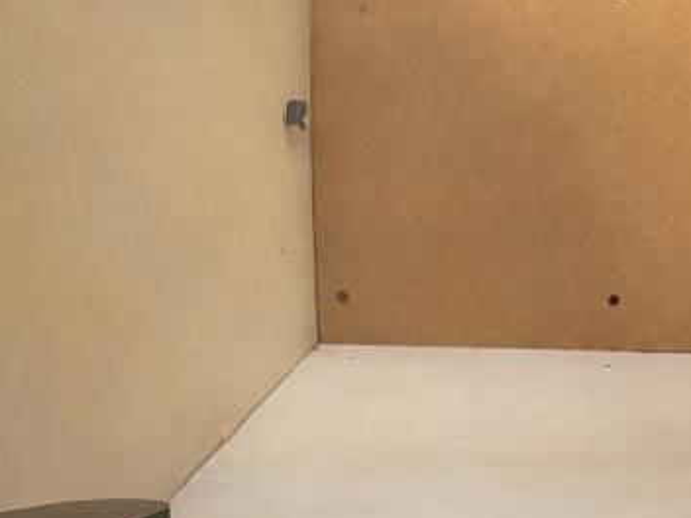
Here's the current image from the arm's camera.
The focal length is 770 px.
measured depth of pixel (409, 4) (metres):
0.74
pixel (265, 420) to pixel (646, 103) dist (metres):
0.47
camera depth of pixel (265, 420) (metres):
0.63
pixel (646, 103) distance from viewpoint (metres):
0.70
